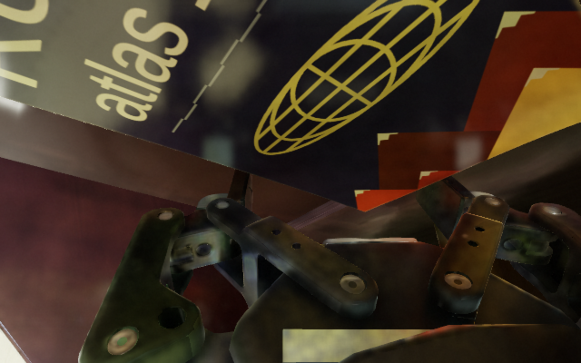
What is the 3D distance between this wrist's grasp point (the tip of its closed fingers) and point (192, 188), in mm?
90

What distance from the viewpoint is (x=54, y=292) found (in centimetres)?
15.8

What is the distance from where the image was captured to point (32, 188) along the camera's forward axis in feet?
0.561

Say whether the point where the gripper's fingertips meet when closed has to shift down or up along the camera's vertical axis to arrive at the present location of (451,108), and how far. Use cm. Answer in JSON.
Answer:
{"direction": "up", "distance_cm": 1.8}

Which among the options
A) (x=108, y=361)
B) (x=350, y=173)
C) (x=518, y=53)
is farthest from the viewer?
(x=350, y=173)

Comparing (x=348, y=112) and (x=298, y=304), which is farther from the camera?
(x=348, y=112)

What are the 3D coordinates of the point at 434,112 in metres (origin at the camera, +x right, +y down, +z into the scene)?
(0.046, -0.022, 0.102)

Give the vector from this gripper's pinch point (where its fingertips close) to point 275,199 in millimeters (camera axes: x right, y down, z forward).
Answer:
(-33, 17, 46)

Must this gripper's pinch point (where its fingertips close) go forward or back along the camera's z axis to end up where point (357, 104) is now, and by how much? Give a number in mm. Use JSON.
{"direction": "back", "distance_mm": 76}

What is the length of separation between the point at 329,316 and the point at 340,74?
0.204ft

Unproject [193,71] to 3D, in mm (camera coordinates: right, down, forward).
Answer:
(-25, -29, 84)

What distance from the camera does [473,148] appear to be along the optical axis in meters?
0.121

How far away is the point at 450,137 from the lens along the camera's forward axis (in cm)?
11.4

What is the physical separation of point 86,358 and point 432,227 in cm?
25.4

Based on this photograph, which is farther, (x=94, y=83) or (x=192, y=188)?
(x=192, y=188)

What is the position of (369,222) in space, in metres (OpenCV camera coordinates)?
(0.062, 0.032, 0.249)

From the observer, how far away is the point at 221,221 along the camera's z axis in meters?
0.105

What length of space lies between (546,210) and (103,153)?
7.83 inches

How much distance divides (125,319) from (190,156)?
113 mm

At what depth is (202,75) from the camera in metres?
0.085

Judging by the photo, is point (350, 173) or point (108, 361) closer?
point (108, 361)

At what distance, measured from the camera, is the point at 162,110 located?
9.6cm

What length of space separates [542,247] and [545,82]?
0.061 metres

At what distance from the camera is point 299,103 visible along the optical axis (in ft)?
0.316

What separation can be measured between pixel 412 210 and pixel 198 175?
15.2cm

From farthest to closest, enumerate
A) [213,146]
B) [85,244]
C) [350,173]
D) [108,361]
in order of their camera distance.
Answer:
[85,244] → [350,173] → [213,146] → [108,361]

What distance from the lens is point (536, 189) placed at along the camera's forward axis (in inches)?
8.14
